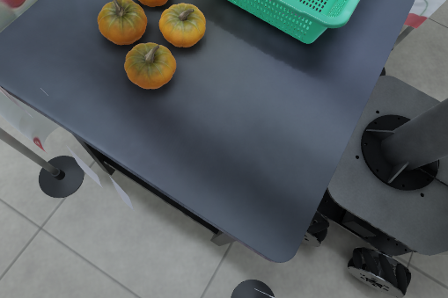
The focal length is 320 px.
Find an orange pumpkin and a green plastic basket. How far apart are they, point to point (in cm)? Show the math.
Orange pumpkin: at (160, 68), depth ≈ 50.4 cm
Green plastic basket: at (340, 7), depth ≈ 55.9 cm
Difference in the image plane ≈ 32.2 cm
Depth difference = 55.9 − 50.4 = 5.5 cm
Total distance = √(difference in the image plane² + depth difference²) = √(32.2² + 5.5²) = 32.7 cm
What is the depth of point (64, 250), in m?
1.119
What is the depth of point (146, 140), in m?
0.513
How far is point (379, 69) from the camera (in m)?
0.604
